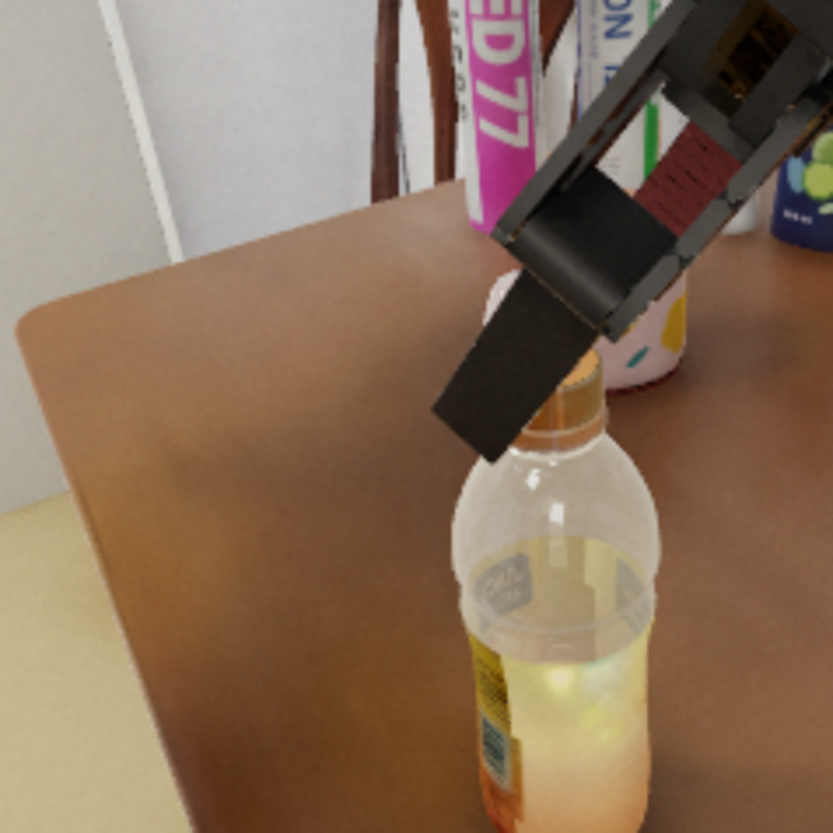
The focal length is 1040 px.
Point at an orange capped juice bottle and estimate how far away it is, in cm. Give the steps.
Pixel: (554, 750)
Endpoints: (472, 651), (650, 628)
Size in pixels = √((650 − 472)² + (651 − 628)²) = 179 px
Real size ≈ 5.9 cm
Distance = focal length × real size / size in pixels = 1040 × 5.9 / 179 = 34.3 cm
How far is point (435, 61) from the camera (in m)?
1.31
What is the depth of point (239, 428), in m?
0.71
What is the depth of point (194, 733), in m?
0.50
